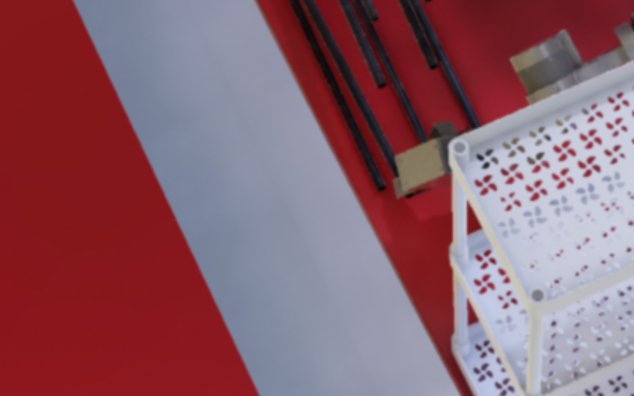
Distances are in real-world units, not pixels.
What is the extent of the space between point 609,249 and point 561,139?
0.14 meters

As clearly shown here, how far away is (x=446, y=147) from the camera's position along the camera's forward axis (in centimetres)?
418.8

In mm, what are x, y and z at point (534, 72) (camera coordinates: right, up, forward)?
(244, 141, 4087)

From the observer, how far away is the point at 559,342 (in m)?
4.02

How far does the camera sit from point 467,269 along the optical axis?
13.318 feet

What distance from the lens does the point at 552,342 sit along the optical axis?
4.02m

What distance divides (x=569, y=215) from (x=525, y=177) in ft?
0.21

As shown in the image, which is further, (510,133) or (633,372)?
(633,372)

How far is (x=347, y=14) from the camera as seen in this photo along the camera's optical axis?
4.28 meters

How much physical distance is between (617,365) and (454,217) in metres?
0.25

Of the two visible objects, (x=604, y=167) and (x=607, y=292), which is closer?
(x=604, y=167)

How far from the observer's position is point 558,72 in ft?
13.40

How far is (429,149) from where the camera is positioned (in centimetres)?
419.4

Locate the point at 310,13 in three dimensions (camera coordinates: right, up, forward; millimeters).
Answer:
(-8, 227, 4474)

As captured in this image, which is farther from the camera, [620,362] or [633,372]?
[633,372]

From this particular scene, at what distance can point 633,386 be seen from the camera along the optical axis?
428.8cm

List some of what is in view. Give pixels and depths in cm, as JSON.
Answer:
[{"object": "black bar", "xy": [385, 60], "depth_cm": 446.5}]

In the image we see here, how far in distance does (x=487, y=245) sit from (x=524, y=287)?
32.6 cm
